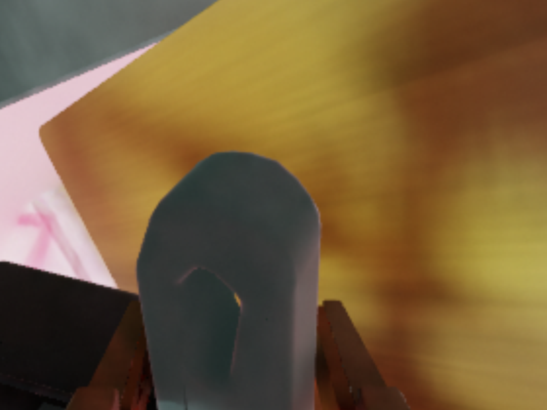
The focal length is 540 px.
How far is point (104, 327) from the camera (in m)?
0.197
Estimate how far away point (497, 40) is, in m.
0.171
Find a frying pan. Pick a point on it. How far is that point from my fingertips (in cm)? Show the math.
Where the fingertips would meet: at (235, 327), depth: about 12.8 cm
Frying pan: at (252, 401), depth: about 9.7 cm
Forward = object depth - fingertip depth = 9.7 - 12.8 = -3.1 cm
Right of the fingertips: about 0.3 cm
Down from the fingertips: about 0.2 cm
Distance = sqrt(forward^2 + right^2 + down^2) = sqrt((-3.1)^2 + 0.3^2 + 0.2^2) = 3.1 cm
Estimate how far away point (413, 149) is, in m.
0.211
